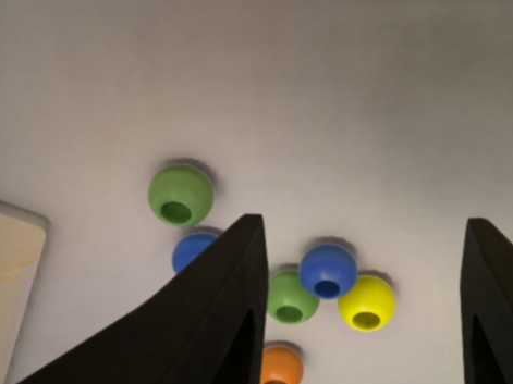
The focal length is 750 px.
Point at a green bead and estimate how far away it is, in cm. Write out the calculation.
Position in the image: (191, 193)
Endpoints: (148, 195), (214, 195)
Span in the image = 214 − 148 = 66 px
Actual span ≈ 1.9 cm
Depth = focal length × actual span / span in the image = 750 × 1.9 / 66 = 21.6 cm
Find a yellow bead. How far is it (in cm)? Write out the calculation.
Position in the image: (363, 304)
Endpoints: (349, 325), (387, 283)
Span in the image = √((387 − 349)² + (325 − 283)²) = 57 px
Actual span ≈ 1.8 cm
Depth = focal length × actual span / span in the image = 750 × 1.8 / 57 = 23.7 cm
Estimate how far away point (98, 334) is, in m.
0.074
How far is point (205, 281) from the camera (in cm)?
8.7
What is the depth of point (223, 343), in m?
0.088
